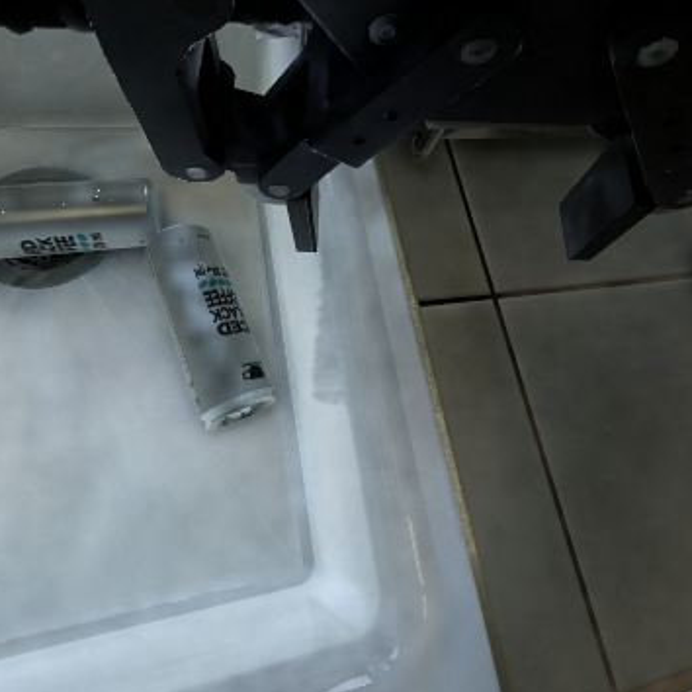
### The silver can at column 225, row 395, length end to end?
0.162 meters.

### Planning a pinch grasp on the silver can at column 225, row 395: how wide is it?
0.055 meters.

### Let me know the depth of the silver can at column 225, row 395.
0.335 meters.

